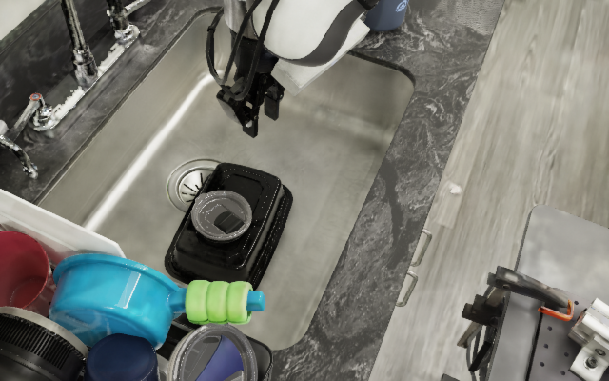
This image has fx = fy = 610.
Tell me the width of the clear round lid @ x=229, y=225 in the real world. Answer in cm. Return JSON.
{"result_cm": 8.8}
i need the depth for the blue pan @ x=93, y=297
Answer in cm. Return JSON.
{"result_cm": 48.9}
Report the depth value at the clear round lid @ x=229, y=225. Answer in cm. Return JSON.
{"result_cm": 88.9}
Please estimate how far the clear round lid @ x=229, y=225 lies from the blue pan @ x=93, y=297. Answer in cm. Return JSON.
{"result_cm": 40.7}
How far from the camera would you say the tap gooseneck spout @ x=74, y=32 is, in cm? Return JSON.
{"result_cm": 83.2}
